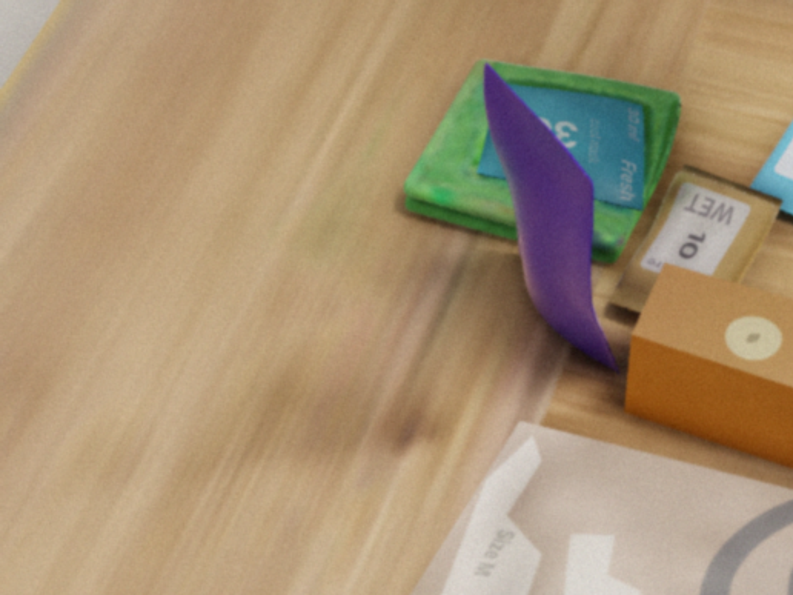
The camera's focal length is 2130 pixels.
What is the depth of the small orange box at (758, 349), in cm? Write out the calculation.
Actual size ≈ 10.0 cm
Edge pixels: (727, 447), (777, 295)
Size in the image = √((777 - 727)² + (447 - 295)²) = 160 px
Depth = focal length × actual size / size in the image = 2130 × 10.0 / 160 = 133.1 cm
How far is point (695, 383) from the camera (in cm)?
127.8
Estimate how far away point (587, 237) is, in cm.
122.7
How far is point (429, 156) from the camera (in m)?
1.42
